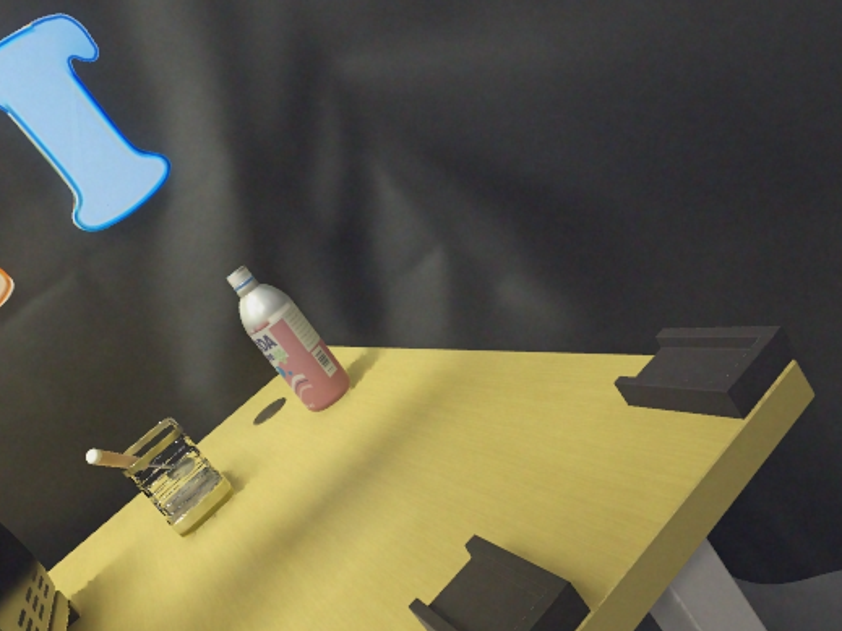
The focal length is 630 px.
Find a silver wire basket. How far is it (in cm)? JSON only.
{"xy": [211, 498], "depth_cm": 68.6}
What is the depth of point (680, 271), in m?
0.927
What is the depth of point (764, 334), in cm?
33.7
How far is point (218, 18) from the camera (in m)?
1.010
